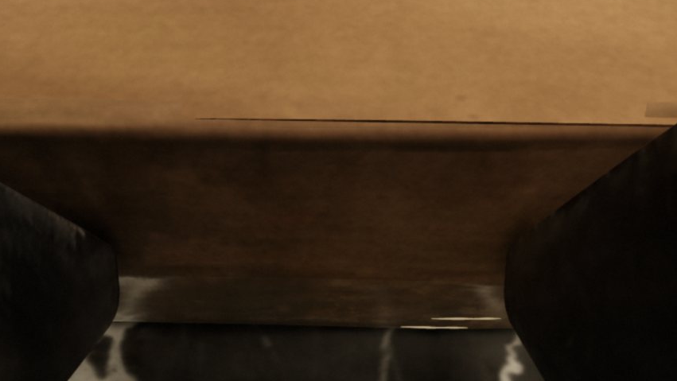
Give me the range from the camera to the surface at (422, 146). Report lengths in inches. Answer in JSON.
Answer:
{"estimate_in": 2.9}
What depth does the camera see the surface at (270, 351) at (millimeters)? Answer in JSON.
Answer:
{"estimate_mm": 114}
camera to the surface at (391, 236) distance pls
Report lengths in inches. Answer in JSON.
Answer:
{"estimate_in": 3.5}
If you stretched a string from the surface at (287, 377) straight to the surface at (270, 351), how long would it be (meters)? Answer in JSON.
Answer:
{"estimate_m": 0.007}
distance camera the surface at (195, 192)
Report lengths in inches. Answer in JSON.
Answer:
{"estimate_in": 3.1}
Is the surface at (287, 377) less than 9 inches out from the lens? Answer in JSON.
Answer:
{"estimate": true}
